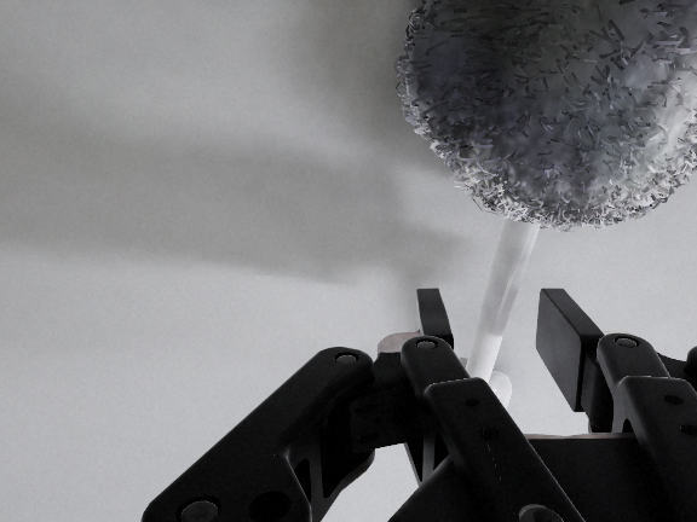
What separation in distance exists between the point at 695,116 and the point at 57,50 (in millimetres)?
153

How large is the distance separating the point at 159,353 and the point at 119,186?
0.079 metres

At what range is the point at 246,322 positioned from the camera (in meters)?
0.209

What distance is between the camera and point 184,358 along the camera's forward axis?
22.2 cm

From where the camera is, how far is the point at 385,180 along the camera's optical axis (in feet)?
0.551

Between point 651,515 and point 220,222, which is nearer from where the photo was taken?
point 651,515

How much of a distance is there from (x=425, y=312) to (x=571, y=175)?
0.182ft

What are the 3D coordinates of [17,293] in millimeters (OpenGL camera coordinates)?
(-117, -11, -198)

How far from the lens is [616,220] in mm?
131

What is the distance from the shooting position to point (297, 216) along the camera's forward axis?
0.177 meters

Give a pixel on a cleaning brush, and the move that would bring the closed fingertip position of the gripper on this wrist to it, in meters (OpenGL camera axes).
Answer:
(621,86), offset (0.005, 0.050, 0.073)

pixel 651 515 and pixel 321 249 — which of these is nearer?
pixel 651 515

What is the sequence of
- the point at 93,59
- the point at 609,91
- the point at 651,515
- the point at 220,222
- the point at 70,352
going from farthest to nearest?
1. the point at 70,352
2. the point at 220,222
3. the point at 93,59
4. the point at 609,91
5. the point at 651,515

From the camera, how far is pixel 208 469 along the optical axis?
3.37 inches

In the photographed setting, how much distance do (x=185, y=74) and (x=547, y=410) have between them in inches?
8.46

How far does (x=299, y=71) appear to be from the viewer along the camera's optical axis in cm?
14.6

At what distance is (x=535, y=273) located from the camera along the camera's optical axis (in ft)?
0.638

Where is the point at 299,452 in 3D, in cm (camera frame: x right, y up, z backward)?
(-0.9, -3.4, -9.6)
